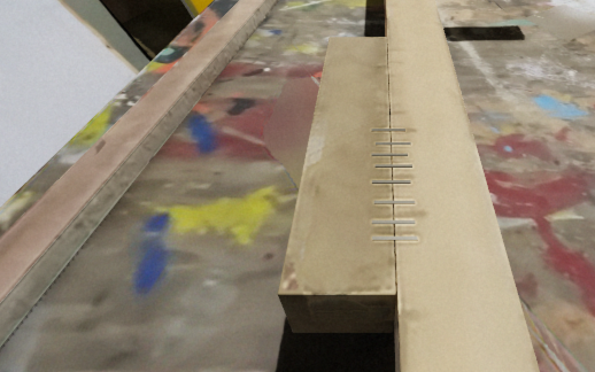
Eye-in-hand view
How far into the scene is the tan wooden strip at (439, 241), counting from the camera? 81 millimetres
How far into the scene is the spot at (375, 132), counting from the camera? 106 millimetres
How far into the scene is the spot at (372, 229), counting from the camera? 86 millimetres
